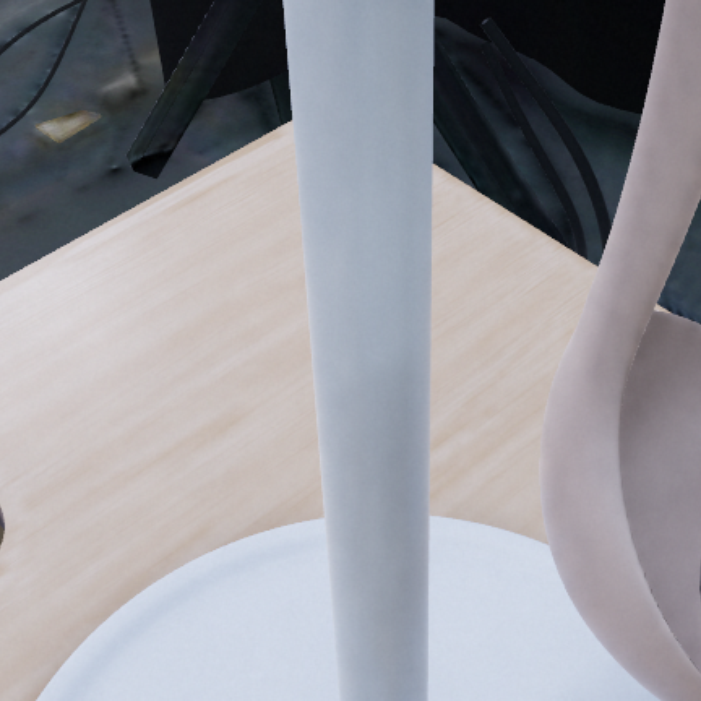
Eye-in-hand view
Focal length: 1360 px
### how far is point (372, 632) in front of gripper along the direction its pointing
Approx. 4.3 inches.

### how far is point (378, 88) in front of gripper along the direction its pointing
Approx. 3.1 inches.

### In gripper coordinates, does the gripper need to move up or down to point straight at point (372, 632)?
Down.

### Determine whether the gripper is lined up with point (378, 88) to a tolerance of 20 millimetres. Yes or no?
yes

